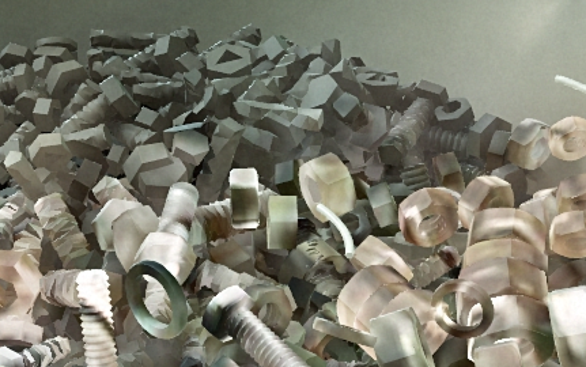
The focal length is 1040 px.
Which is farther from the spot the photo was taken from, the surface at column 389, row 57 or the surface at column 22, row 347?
surface at column 389, row 57

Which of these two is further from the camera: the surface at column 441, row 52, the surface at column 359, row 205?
surface at column 441, row 52

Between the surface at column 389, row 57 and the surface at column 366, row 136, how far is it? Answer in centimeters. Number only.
5.4

